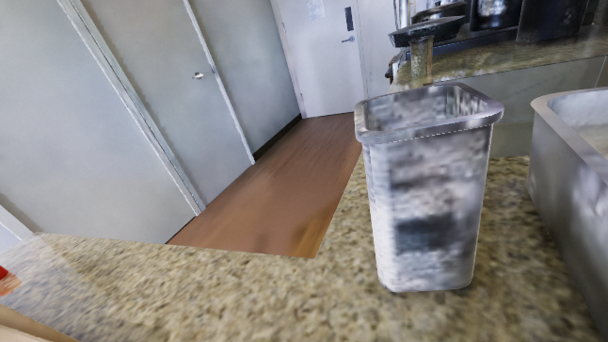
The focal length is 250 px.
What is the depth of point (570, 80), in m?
0.608
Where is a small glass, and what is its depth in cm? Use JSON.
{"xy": [423, 51], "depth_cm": 74.0}
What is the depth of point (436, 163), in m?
0.134
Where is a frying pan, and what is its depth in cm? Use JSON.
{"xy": [434, 26], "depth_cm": 98.7}
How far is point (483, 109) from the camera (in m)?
0.133
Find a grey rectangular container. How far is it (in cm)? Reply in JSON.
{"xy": [422, 191], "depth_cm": 14.5}
